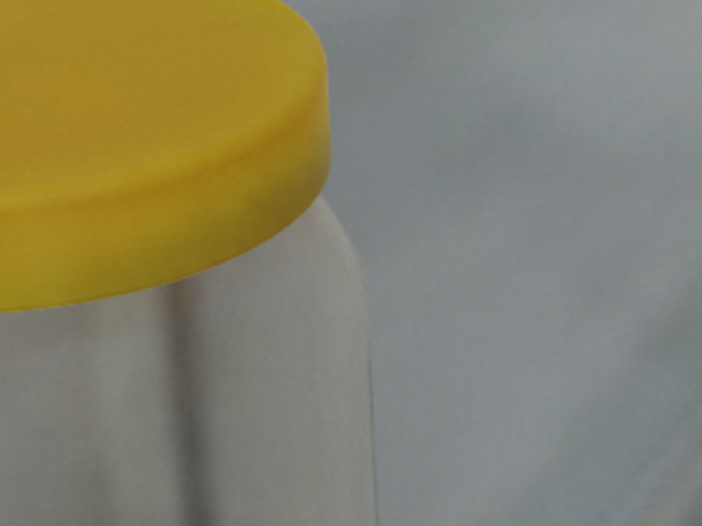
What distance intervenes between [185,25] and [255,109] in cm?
3.9

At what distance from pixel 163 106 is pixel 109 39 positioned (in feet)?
0.104

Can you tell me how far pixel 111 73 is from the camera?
0.899 m

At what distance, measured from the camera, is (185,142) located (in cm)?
87.1

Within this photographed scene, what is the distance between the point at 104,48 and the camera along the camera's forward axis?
2.982ft

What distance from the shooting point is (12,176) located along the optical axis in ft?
2.826

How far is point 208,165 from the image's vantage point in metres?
0.867

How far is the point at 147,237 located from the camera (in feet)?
2.833

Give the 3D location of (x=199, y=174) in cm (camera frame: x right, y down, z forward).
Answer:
(-2.3, -1.4, 86.6)

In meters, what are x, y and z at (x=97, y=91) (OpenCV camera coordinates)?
(-0.040, -0.027, 0.892)

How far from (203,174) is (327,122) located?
1.62 inches

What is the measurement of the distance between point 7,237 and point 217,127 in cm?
4.1

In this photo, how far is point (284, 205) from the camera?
0.884 m

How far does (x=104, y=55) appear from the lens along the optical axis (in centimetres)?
90.6

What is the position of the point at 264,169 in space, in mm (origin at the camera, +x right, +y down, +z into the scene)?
(-14, -15, 877)

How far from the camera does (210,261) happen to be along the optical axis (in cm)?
87.2

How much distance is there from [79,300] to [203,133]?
3.4 cm
